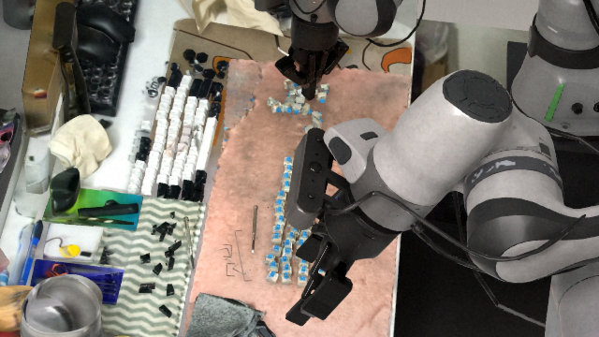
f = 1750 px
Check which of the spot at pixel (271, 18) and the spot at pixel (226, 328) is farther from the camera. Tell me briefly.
Probably the spot at pixel (271, 18).

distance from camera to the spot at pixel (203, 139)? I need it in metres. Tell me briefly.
It's roughly 2.72 m from the lens.

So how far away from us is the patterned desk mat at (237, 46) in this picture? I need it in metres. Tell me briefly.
Somewhere near 2.89 m.

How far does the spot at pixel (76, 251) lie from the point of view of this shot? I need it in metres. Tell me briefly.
Close to 2.53 m.

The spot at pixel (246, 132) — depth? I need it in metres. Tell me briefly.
2.75 m or so.

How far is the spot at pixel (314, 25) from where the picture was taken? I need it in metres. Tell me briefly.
Estimated at 2.65 m.

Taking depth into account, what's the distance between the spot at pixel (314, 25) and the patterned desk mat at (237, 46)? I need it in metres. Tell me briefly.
Approximately 0.27 m.

